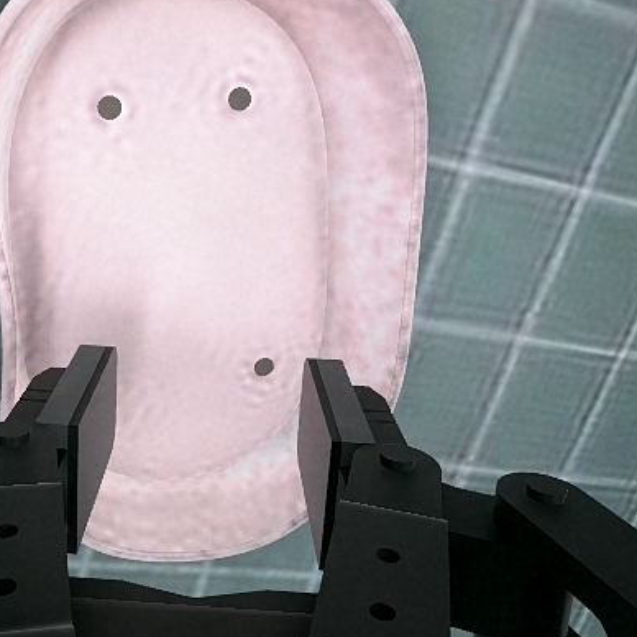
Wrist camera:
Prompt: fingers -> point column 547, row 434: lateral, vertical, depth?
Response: Right by 109 mm, down by 55 mm and forward by 104 mm.

